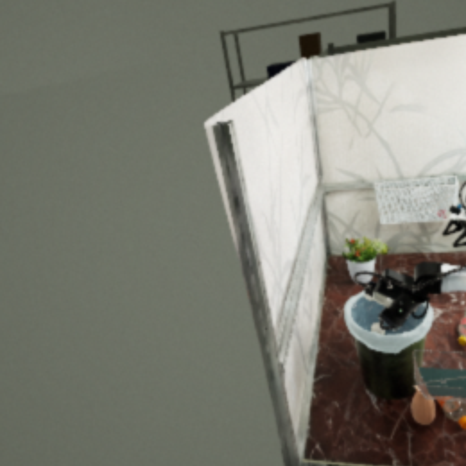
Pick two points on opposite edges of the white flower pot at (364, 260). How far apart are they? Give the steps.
Real size ≈ 17.4 cm
Edge pixels: (347, 266), (376, 238)
Size in pixels = √((376 − 347)² + (266 − 238)²) = 40 px
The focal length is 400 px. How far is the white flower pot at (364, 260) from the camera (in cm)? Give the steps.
Depth = focal length × real size / size in pixels = 400 × 17.4 / 40 = 174.0 cm
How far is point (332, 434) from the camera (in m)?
1.160
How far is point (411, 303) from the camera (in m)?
1.099
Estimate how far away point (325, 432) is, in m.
1.169
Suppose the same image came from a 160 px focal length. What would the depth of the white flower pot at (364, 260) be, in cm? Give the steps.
Depth = focal length × real size / size in pixels = 160 × 17.4 / 40 = 69.6 cm
